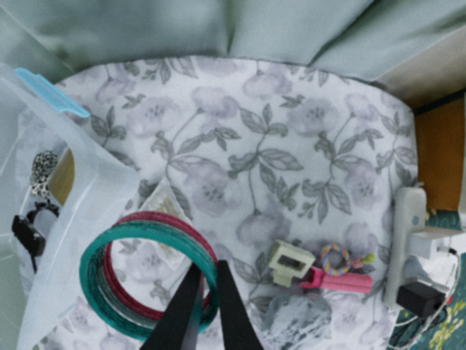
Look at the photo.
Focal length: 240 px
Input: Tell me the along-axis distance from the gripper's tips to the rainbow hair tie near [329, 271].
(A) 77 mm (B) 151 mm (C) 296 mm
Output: (A) 77 mm
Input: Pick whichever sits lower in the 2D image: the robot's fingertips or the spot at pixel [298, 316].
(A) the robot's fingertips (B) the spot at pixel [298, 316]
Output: (B) the spot at pixel [298, 316]
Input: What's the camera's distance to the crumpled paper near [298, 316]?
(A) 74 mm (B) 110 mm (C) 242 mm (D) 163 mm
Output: (C) 242 mm
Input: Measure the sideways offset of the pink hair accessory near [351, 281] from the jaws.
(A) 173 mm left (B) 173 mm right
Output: (B) 173 mm right
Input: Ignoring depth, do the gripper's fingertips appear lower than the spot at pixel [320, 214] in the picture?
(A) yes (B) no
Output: (A) yes
